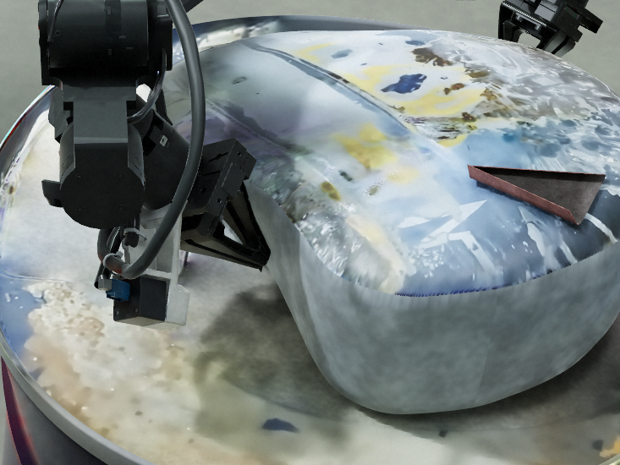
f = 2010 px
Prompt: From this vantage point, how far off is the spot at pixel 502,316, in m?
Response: Approximately 1.42 m.

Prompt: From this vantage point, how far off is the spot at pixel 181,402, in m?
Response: Approximately 1.50 m.

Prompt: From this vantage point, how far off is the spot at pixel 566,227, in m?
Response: Approximately 1.44 m.

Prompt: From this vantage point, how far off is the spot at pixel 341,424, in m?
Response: Approximately 1.50 m.

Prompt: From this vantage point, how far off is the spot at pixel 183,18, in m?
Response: Approximately 1.33 m.

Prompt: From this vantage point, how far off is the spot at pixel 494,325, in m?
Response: Approximately 1.43 m.

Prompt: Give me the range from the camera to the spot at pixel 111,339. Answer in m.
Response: Estimated at 1.54 m.

